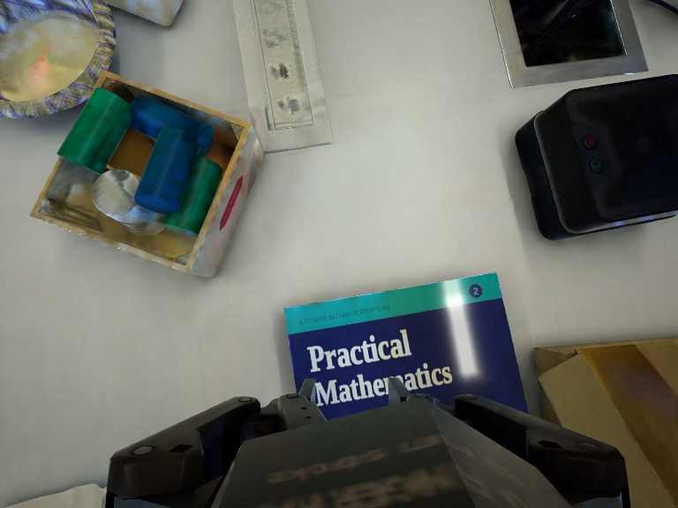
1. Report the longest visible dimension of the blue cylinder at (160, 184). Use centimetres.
I'd put the blue cylinder at (160, 184) at 6.6 centimetres.
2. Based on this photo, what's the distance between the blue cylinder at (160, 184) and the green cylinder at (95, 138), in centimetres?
roughly 6.8 centimetres
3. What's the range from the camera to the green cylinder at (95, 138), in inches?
Approximately 9.8 inches.
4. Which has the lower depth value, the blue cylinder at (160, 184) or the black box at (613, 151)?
The blue cylinder is nearer.
